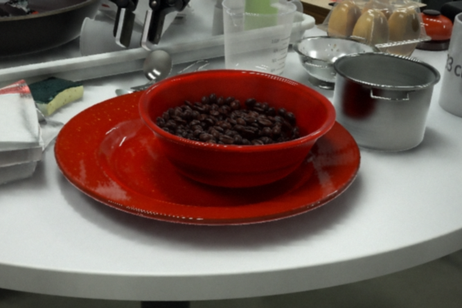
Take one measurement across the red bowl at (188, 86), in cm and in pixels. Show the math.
Physical span ≈ 14.0 cm
Edge pixels: (149, 128), (330, 128)
Span in pixels = 330 - 149 = 181 px
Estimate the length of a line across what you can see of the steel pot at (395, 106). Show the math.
Physical span ≈ 8.8 cm
Edge pixels: (333, 99), (430, 104)
Span in pixels = √((430 - 333)² + (104 - 99)²) = 97 px
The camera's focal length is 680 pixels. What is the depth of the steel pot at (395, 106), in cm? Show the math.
Distance = focal length · physical span / span in pixels = 680 · 8.8 / 97 = 61.7 cm
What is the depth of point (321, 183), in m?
0.533
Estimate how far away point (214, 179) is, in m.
0.531
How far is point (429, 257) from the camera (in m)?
0.510
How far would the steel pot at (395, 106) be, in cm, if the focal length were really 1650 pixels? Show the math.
Distance = focal length · physical span / span in pixels = 1650 · 8.8 / 97 = 149.7 cm
